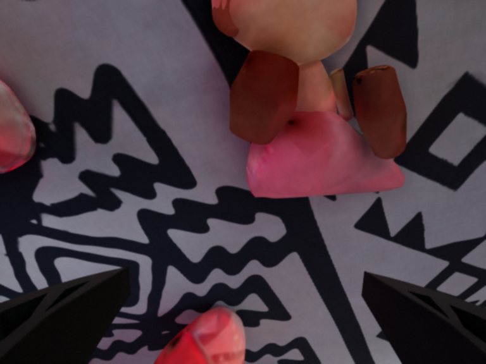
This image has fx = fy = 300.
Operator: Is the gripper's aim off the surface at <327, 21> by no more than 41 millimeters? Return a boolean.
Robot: false
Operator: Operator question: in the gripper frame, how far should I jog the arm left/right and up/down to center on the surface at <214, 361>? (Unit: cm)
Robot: 2.1 centimeters left / 10.7 centimeters down
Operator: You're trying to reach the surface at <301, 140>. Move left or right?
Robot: right
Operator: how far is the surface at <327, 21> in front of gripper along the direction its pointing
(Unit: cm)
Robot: 0.7 centimeters
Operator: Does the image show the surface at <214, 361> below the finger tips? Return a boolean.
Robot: true
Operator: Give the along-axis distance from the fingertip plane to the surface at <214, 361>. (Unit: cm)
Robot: 8.5 centimeters
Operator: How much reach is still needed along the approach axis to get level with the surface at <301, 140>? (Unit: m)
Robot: 0.008 meters
